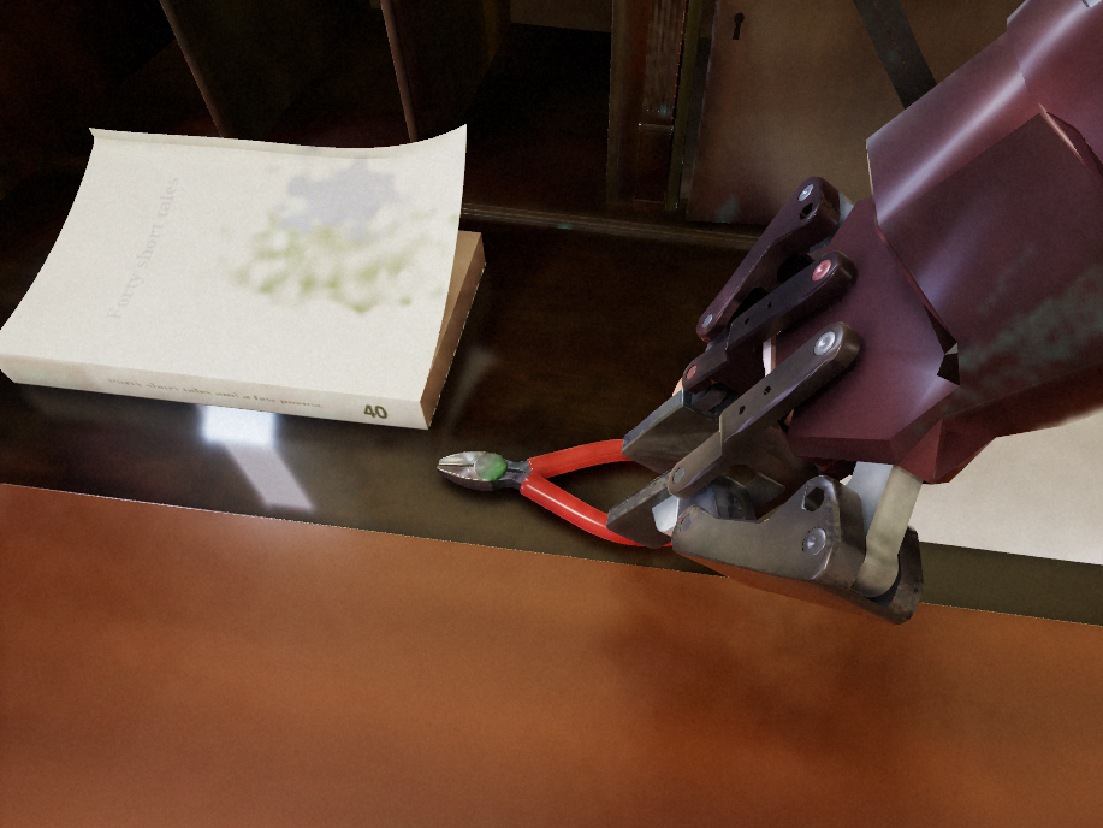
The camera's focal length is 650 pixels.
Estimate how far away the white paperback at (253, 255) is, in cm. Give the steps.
Physical span ≈ 20.4 cm
Opposite edges: (60, 234), (479, 281)
Span in pixels = √((479 - 60)² + (281 - 234)²) = 422 px
Distance from the camera = focal length · physical span / span in pixels = 650 · 20.4 / 422 = 31.4 cm
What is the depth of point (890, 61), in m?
0.136
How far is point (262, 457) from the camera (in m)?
0.290
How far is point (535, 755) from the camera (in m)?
0.222
